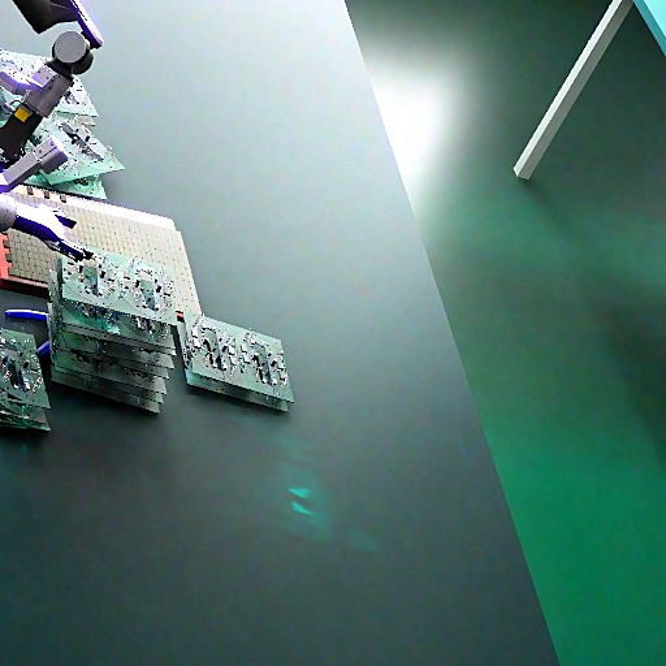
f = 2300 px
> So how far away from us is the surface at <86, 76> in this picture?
4.60 m
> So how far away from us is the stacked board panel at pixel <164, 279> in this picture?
3.85 m
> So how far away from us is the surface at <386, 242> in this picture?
4.61 m
